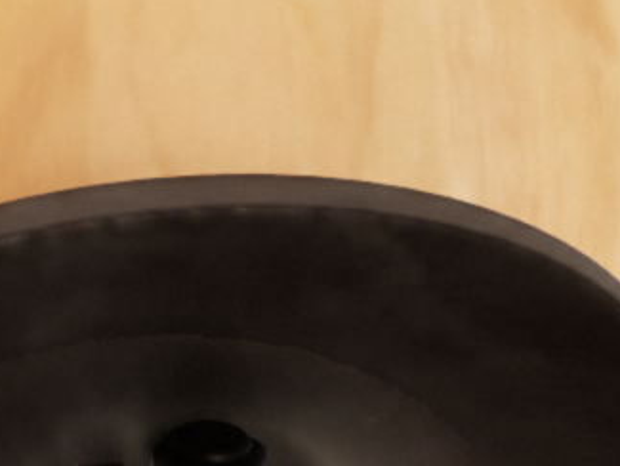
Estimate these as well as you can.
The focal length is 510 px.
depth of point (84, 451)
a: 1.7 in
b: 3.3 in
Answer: b
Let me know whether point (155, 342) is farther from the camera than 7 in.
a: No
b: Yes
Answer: a
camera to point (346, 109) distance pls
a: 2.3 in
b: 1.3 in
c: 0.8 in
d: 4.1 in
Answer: d
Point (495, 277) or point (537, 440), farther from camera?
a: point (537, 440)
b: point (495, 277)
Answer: a
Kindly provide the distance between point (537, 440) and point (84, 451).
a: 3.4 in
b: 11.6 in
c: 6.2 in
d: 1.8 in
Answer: a
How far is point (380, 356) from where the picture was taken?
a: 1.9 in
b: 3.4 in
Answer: b
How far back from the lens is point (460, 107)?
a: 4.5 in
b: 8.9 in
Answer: a
